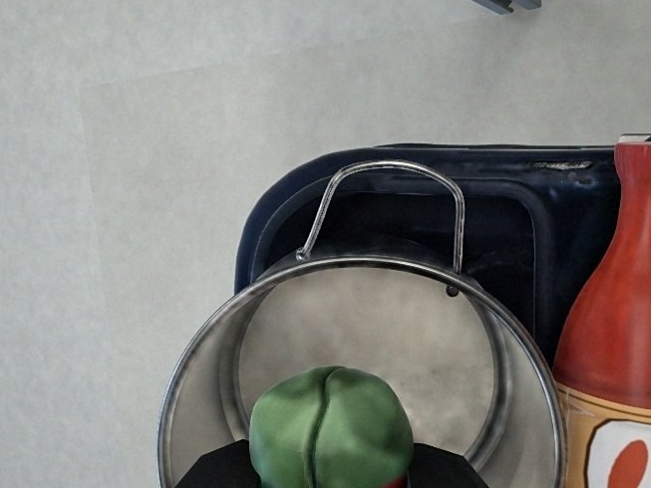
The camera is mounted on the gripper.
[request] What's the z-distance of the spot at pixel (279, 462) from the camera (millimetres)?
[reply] Approximately 150 millimetres.
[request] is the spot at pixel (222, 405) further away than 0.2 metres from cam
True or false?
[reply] True.
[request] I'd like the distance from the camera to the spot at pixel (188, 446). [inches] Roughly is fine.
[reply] Approximately 8 inches.
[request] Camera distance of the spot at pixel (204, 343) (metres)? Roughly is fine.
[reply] Approximately 0.19 metres.
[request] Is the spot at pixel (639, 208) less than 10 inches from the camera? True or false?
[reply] True.
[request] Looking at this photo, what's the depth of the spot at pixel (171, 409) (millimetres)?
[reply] Approximately 194 millimetres.
